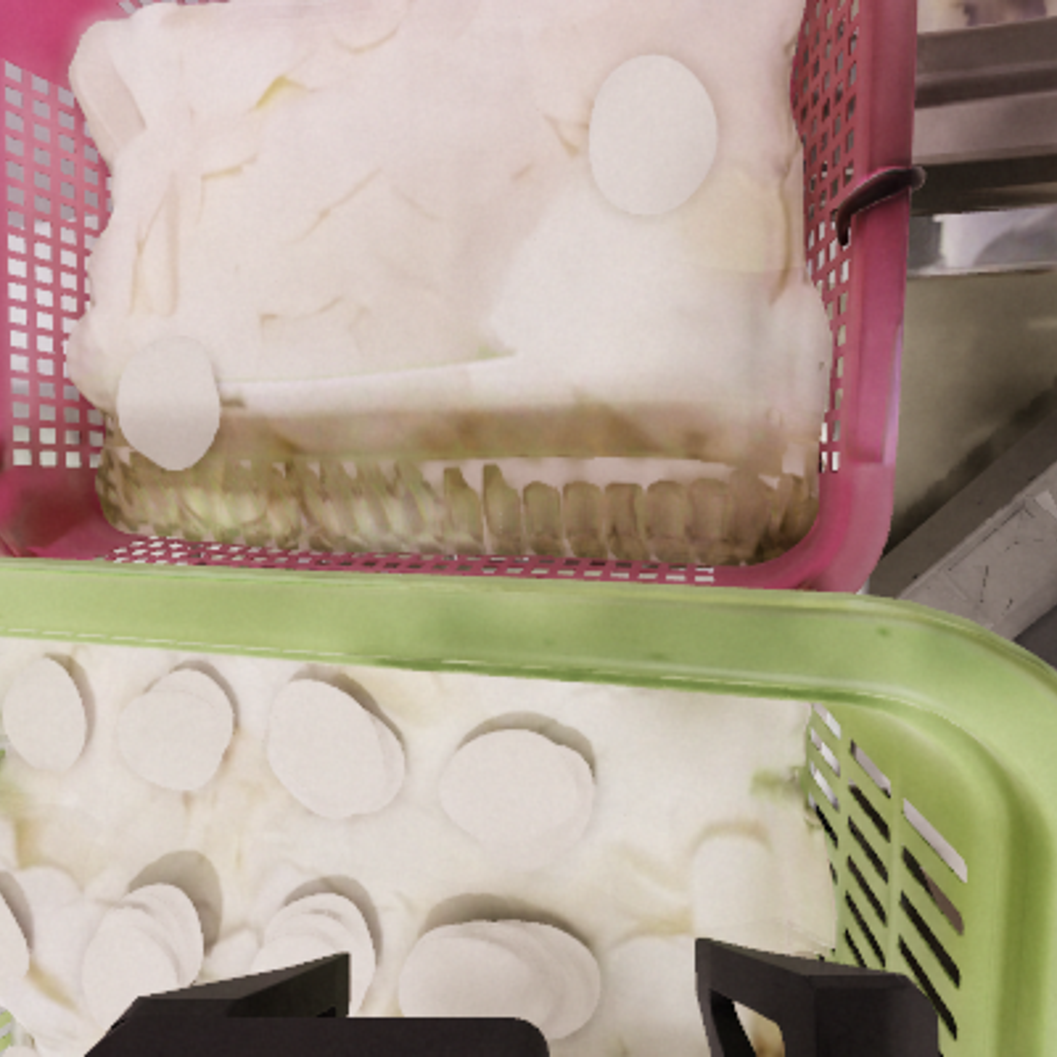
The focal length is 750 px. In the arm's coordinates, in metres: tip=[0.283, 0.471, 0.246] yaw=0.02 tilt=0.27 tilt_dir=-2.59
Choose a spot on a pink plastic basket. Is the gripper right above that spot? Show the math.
Pink plastic basket: pixel (19, 30)
Spot straight below the gripper: (603, 744)
Offset right in the picture ≈ -0.269 m
Offset up in the picture ≈ 0.329 m
Picture right, in the arm's axes = (cos(yaw), sin(yaw)) = (cos(0.02), sin(0.02)) = (1.000, 0.020)
Picture up, in the arm's axes = (-sin(yaw), cos(yaw)) = (-0.020, 1.000)
Move = offset right · picture right + offset up · picture up = -0.269 · (1.000, 0.020) + 0.329 · (-0.020, 1.000) = (-0.276, 0.324) m
Target = tip + move = (0.283, 0.471) + (-0.276, 0.324) = (0.007, 0.795) m
Length of the move = √((-0.276)² + 0.324²) = 0.426 m
Lined up (within 0.02 m)? 0.426 ≥ 0.02, so no
